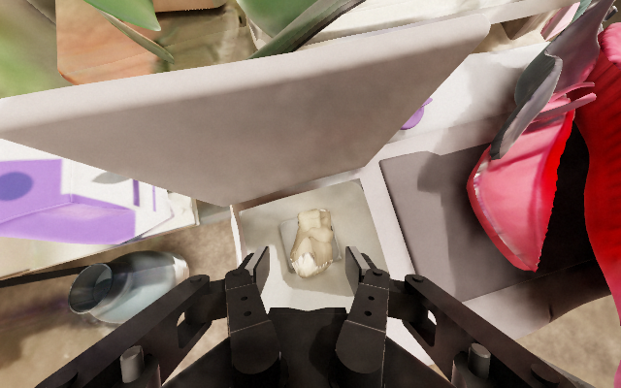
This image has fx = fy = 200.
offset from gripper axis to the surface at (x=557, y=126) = Right 25.9 centimeters / up 11.1 centimeters.
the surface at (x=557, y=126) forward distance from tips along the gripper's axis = 6.7 centimeters.
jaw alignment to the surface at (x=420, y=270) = Right 13.6 centimeters / down 5.3 centimeters.
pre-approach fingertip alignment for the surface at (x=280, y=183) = Left 3.0 centimeters / up 5.1 centimeters.
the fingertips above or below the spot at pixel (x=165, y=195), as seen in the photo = Below.
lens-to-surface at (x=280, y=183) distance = 22.6 centimeters.
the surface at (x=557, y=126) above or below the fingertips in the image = Above.
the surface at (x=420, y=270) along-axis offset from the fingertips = 8.3 centimeters.
